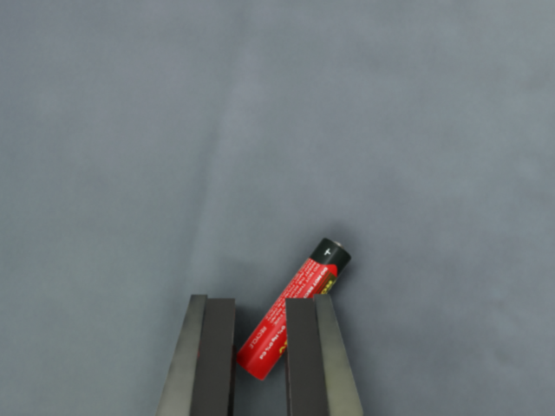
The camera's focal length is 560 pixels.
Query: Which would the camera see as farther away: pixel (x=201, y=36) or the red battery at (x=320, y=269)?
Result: pixel (x=201, y=36)
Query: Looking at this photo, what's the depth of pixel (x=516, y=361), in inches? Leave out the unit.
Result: 6.6
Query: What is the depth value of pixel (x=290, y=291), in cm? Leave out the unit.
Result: 15.9
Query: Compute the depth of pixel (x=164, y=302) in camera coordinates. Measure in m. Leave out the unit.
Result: 0.182
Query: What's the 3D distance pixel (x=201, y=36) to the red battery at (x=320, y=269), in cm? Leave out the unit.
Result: 9.9
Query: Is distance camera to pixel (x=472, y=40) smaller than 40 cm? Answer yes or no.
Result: yes
